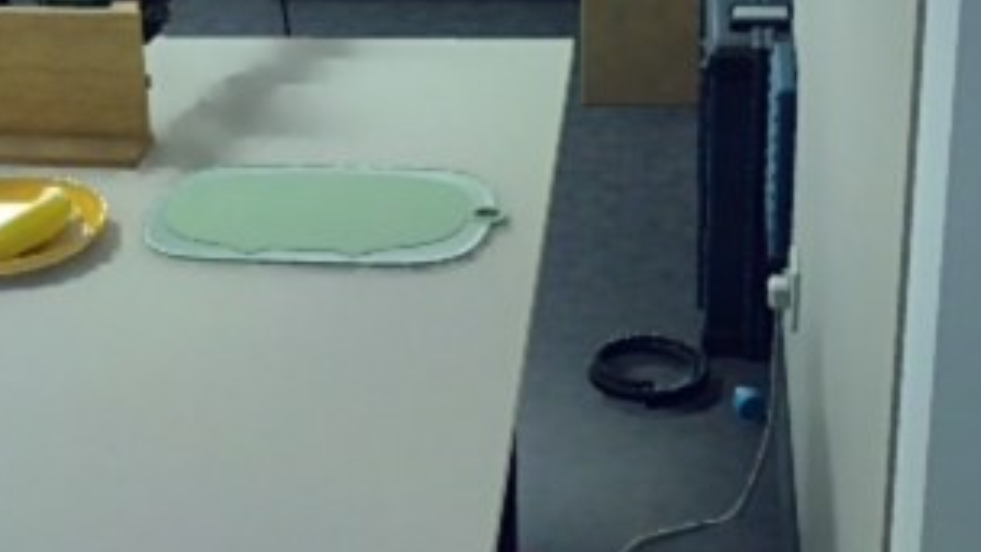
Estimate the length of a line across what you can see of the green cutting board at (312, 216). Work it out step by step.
Real size ≈ 34.6 cm
Edge pixels: (146, 216), (509, 216)
Apparent size = 509 − 146 = 363 px
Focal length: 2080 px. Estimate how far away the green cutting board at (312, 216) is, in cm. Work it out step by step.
Depth = focal length × real size ÷ apparent size = 2080 × 34.6 ÷ 363 = 198.3 cm
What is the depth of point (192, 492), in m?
1.54
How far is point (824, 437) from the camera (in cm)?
212.6
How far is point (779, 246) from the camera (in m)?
2.82
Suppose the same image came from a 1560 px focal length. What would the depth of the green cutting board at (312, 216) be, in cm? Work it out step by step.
Depth = focal length × real size ÷ apparent size = 1560 × 34.6 ÷ 363 = 148.7 cm
